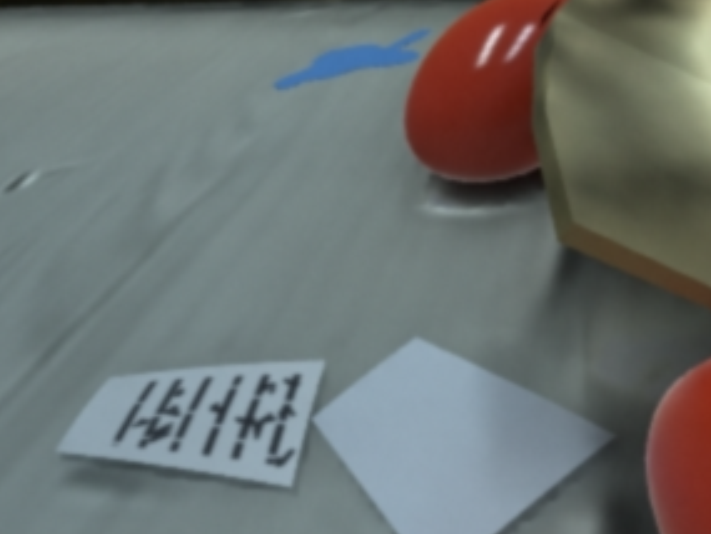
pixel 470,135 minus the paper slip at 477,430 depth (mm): 37
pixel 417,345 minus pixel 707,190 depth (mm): 31
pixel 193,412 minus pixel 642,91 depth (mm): 22
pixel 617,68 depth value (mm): 69
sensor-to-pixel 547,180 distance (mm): 58
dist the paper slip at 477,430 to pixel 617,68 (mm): 42
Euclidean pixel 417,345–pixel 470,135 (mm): 40
